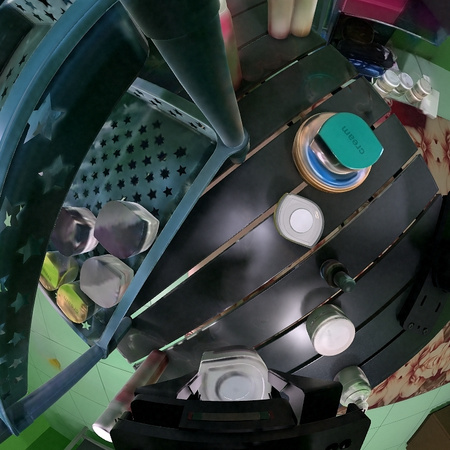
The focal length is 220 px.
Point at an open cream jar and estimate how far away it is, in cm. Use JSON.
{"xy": [297, 222], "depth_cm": 19.8}
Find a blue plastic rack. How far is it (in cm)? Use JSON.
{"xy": [99, 34], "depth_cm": 3.3}
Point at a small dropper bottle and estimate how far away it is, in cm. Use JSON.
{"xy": [328, 275], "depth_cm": 20.3}
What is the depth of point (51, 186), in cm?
6.6
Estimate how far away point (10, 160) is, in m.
0.03
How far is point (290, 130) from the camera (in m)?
0.23
